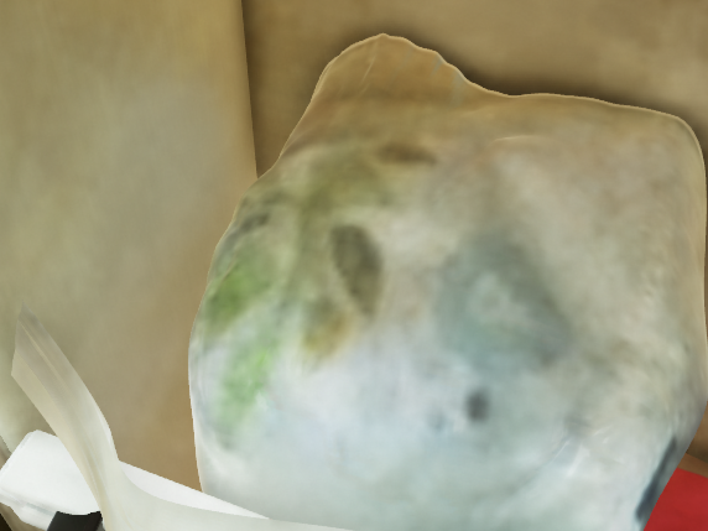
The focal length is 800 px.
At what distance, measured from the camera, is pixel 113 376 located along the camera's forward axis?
0.148 meters

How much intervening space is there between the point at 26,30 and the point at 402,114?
0.061 metres

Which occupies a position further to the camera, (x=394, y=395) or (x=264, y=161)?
(x=264, y=161)

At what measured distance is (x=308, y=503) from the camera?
11.6 cm

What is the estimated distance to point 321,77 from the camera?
163mm

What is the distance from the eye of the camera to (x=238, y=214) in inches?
5.38

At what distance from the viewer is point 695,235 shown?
136 mm

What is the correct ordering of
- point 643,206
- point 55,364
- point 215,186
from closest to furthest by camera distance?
1. point 55,364
2. point 643,206
3. point 215,186

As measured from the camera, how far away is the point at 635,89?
14.4 centimetres

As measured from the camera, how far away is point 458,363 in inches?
4.47

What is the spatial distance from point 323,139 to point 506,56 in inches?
1.51

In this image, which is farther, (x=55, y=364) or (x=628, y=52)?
(x=628, y=52)

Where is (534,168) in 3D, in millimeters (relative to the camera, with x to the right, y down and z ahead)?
(29, -16, 128)

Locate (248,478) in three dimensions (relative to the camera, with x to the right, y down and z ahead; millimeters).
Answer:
(-15, 31, 118)

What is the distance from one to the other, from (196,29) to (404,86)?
1.47 inches

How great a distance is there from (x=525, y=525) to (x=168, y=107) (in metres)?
0.091

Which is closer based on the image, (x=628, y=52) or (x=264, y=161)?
(x=628, y=52)

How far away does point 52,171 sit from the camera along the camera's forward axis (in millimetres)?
116

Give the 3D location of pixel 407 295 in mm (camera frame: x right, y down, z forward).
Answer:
(8, 4, 120)

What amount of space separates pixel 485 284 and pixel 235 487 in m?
0.047

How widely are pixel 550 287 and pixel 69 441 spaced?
67 millimetres

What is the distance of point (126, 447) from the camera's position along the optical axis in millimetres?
161

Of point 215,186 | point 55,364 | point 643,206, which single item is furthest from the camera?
point 215,186
